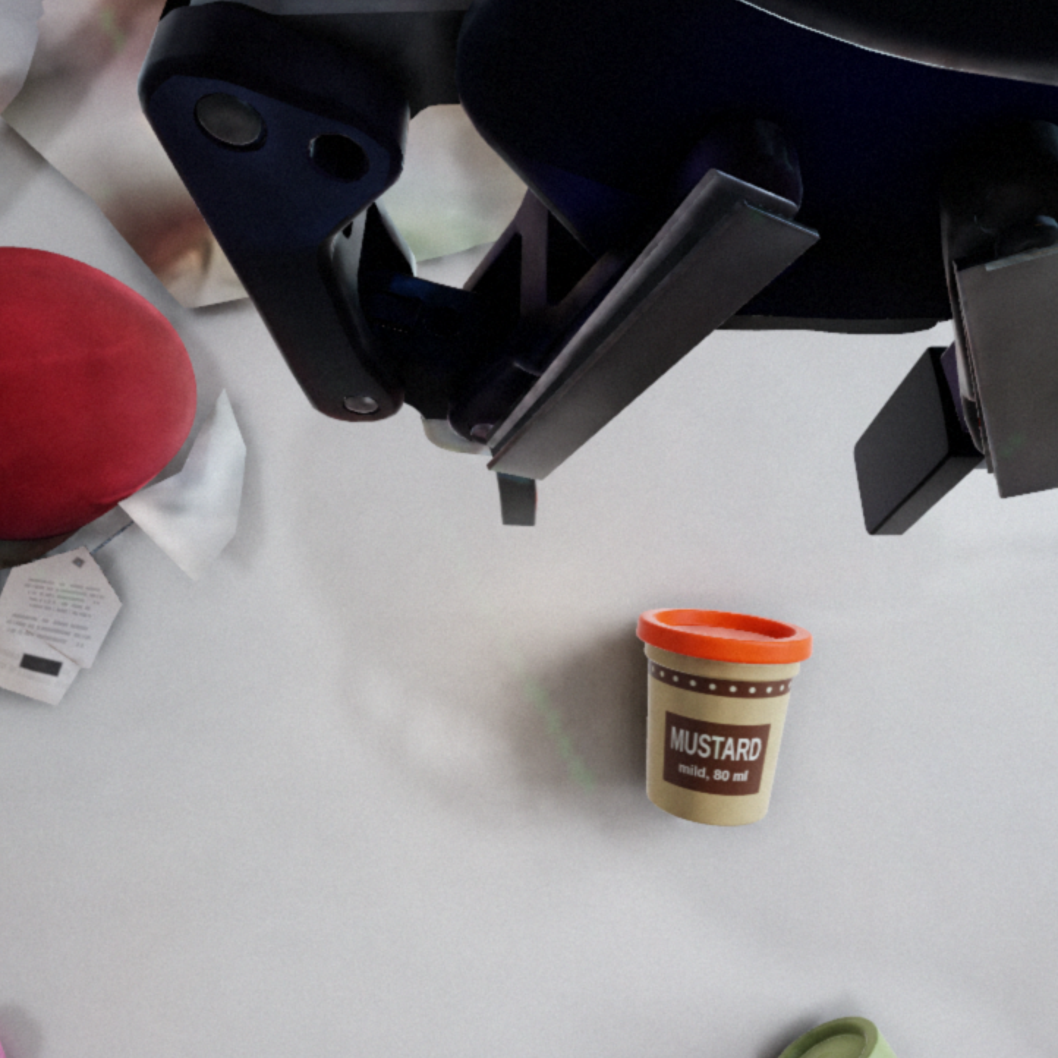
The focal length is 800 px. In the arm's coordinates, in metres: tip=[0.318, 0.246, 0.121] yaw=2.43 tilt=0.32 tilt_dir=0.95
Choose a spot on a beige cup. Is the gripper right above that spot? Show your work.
Beige cup: pixel (724, 733)
Where the gripper would land: (630, 540)
Offset right in the image: about 0.022 m
Offset up in the image: about -0.056 m
Image right, in the arm's axes = (cos(yaw), sin(yaw)) = (cos(2.43), sin(2.43)) = (-0.757, 0.653)
Image up, in the arm's axes = (-sin(yaw), cos(yaw)) = (-0.653, -0.757)
Move = offset right * image right + offset up * image up = 0.022 * (-0.757, 0.653) + (-0.056) * (-0.653, -0.757) = (0.020, 0.057) m
New position = tip + move = (0.318, 0.246) + (0.020, 0.057) = (0.338, 0.303) m
Distance to move = sqrt(0.020^2 + 0.057^2) = 0.060 m
Lined up (within 0.02 m)? 0.060 >= 0.02, so no
